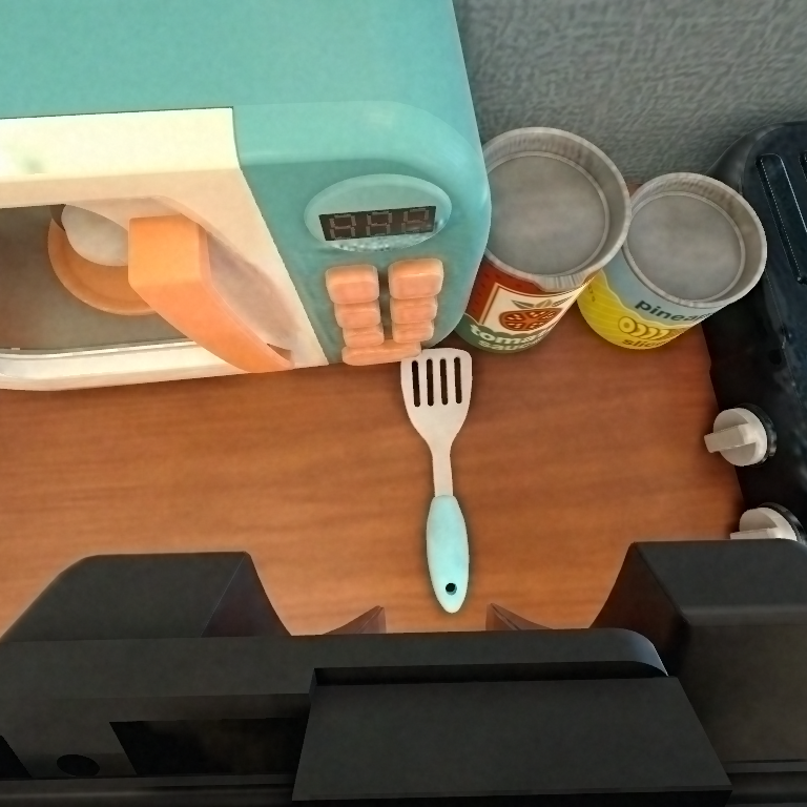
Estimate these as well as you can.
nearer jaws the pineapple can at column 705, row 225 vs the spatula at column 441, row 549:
The spatula.
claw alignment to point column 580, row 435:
Right 7.8 centimeters and up 0.9 centimeters.
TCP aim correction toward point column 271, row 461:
Left 7.9 centimeters and up 0.2 centimeters.
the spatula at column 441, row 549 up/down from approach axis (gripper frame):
Down 2.7 centimeters.
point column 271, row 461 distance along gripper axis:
8.9 centimeters.
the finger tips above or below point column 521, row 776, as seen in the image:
Above.
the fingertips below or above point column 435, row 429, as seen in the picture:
Below.
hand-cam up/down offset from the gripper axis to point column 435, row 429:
Up 1.4 centimeters.
